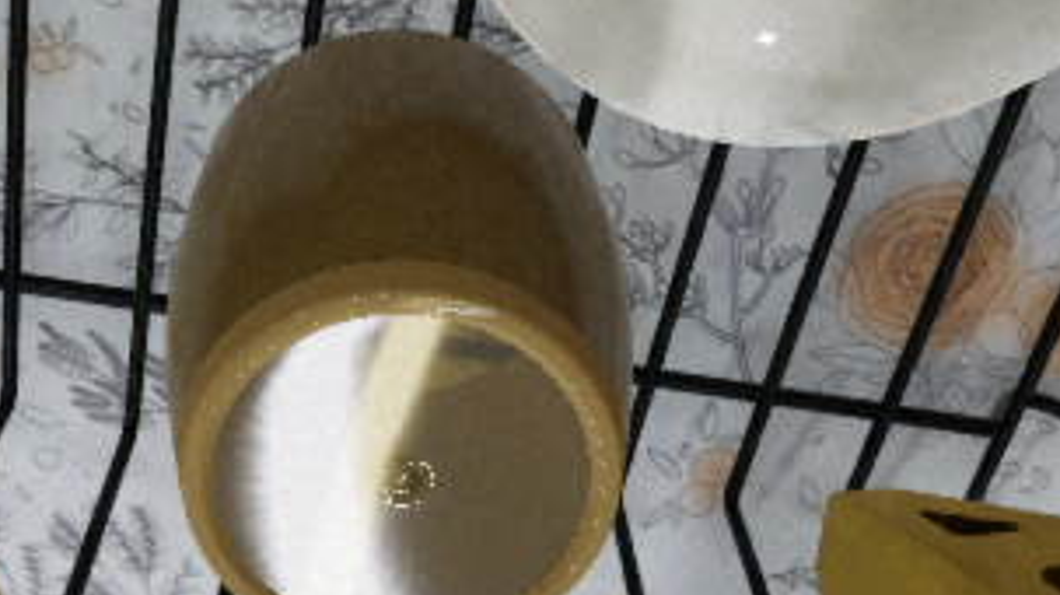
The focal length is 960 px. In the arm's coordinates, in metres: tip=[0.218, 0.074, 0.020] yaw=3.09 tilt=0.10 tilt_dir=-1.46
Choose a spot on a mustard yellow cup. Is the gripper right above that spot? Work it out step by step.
Mustard yellow cup: at (362, 278)
Spot straight below the gripper: (413, 494)
Offset right in the picture ≈ -0.003 m
Offset up in the picture ≈ 0.027 m
Picture right, in the arm's axes = (cos(yaw), sin(yaw)) = (cos(3.09), sin(3.09)) = (-0.999, 0.052)
Picture up, in the arm's axes = (-sin(yaw), cos(yaw)) = (-0.052, -0.999)
Move = offset right × picture right + offset up × picture up = -0.003 × (-0.999, 0.052) + 0.027 × (-0.052, -0.999) = (0.002, -0.027) m
Goal = tip + move = (0.218, 0.074) + (0.002, -0.027) = (0.220, 0.047) m
Length of the move = √(0.002² + (-0.027)²) = 0.027 m
Lined up (within 0.02 m)? 0.027 ≥ 0.02, so no
